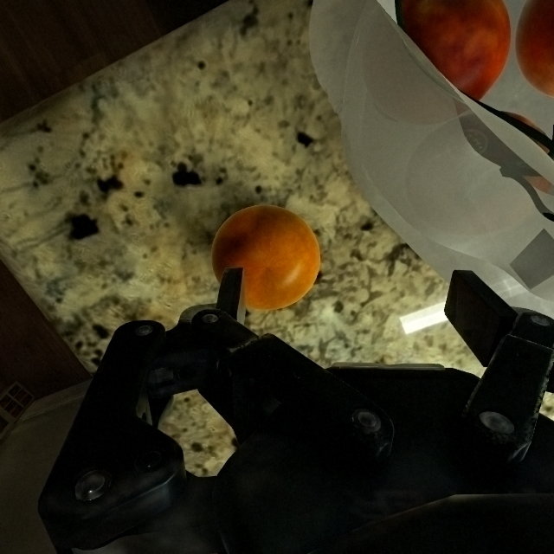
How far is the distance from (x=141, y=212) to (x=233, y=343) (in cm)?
17.5

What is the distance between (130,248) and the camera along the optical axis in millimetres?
258

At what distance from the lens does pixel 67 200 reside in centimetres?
24.4

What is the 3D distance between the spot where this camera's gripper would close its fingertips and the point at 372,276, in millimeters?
102

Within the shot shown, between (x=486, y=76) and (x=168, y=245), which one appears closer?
(x=486, y=76)

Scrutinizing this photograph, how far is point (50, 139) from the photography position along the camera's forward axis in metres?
0.229

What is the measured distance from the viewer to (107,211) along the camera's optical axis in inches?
9.74

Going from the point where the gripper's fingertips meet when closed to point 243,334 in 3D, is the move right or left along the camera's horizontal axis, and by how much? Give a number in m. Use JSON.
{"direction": "left", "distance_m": 0.039}

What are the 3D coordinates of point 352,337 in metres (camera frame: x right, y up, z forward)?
(0.057, -0.046, 0.288)

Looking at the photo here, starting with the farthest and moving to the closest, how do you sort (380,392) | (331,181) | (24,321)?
(24,321)
(331,181)
(380,392)

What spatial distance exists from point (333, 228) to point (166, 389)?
0.170 metres

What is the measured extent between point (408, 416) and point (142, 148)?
0.704 feet

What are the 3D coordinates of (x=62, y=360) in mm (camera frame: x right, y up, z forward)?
(-788, -307, 1399)

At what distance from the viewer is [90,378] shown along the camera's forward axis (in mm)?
1434

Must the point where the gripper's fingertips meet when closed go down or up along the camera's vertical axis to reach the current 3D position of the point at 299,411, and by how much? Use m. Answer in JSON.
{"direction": "down", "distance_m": 0.029}

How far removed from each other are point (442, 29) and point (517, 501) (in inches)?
6.75

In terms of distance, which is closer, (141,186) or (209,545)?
(209,545)

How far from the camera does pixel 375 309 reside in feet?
0.912

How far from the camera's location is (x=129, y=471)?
6.8cm

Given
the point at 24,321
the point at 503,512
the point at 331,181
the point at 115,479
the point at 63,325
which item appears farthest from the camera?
the point at 24,321

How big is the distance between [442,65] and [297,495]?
0.549ft

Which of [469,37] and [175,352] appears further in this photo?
[469,37]

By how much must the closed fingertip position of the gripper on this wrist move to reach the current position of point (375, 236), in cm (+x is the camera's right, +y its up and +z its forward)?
(3.7, 2.6, 8.3)

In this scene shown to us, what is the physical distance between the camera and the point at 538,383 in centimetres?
8.4

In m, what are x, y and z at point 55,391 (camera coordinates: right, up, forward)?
(-0.848, -0.440, 1.458)

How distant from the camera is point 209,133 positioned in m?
0.228

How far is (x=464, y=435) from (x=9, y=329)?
1.610m
